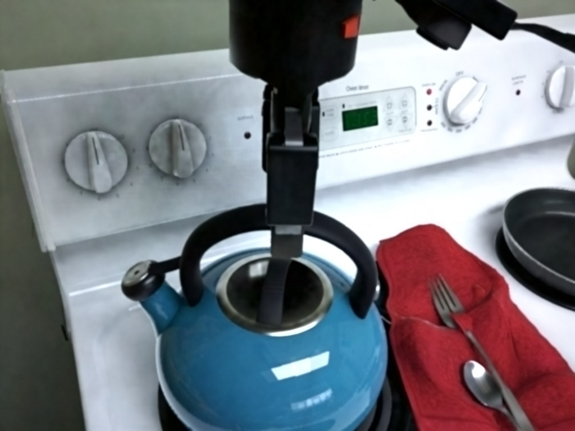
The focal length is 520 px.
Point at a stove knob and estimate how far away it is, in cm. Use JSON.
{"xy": [173, 151], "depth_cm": 46.8}
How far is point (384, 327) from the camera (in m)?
0.553
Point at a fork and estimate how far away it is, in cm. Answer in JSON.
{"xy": [514, 409], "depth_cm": 47.3}
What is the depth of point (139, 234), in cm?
56.4
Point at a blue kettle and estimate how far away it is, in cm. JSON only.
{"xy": [347, 360], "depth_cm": 39.3}
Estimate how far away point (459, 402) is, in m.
0.472
